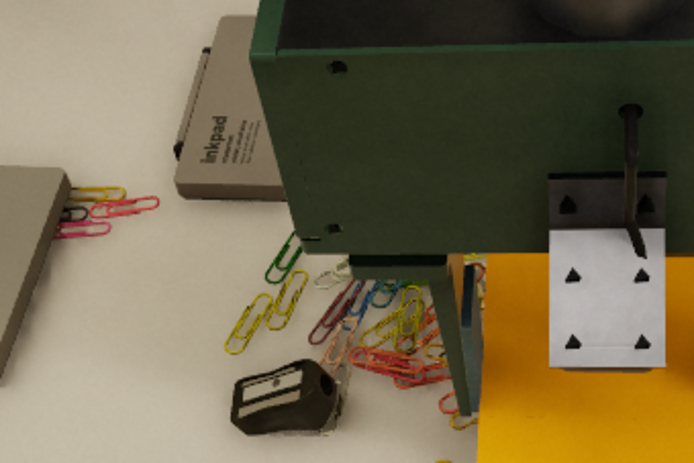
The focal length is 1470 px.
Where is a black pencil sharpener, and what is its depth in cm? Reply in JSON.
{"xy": [303, 406], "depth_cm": 49.7}
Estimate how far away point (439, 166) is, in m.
0.343
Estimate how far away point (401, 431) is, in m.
0.509
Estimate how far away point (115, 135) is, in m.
0.612
